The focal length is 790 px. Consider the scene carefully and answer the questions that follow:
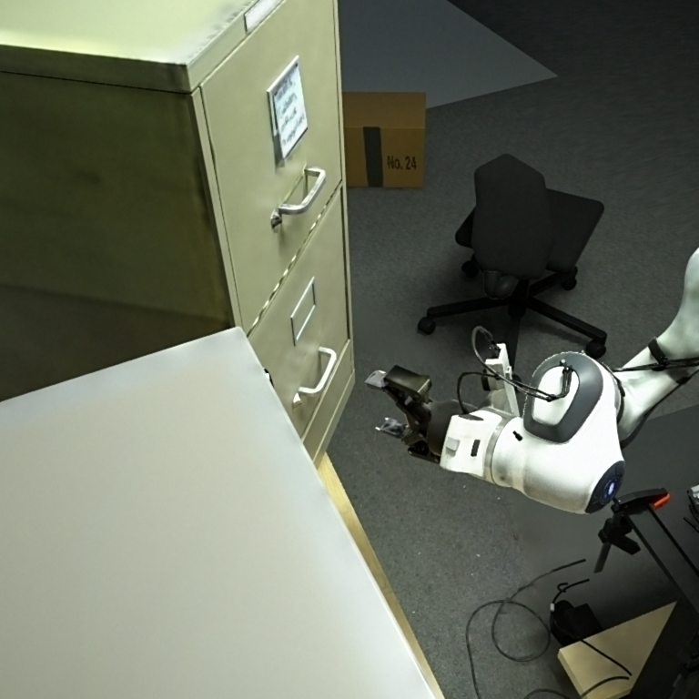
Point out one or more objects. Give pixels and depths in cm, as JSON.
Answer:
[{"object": "chair", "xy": [515, 195], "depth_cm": 228.7}, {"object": "note card", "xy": [288, 137], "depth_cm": 88.2}]

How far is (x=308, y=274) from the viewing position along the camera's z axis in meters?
1.075

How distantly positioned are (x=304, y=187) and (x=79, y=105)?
0.329 m

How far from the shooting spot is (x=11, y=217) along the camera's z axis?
0.852 meters

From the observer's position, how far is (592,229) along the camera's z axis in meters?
2.525

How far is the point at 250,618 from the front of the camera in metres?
0.396

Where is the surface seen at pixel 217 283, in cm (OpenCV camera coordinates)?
(-13.7, -6.9, 82.1)

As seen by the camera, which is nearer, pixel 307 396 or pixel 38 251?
pixel 38 251

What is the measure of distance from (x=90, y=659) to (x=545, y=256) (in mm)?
2123

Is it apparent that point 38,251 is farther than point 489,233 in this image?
No

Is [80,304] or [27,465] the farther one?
[80,304]

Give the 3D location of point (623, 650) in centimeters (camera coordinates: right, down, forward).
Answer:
(64.7, 71.0, 185.6)

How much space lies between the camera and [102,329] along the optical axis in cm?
93.8

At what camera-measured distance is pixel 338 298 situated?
1.244m

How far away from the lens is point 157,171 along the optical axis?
2.436ft

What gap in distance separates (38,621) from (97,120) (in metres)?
0.481

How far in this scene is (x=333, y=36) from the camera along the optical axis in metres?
0.982

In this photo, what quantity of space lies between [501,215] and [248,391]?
191.1 cm
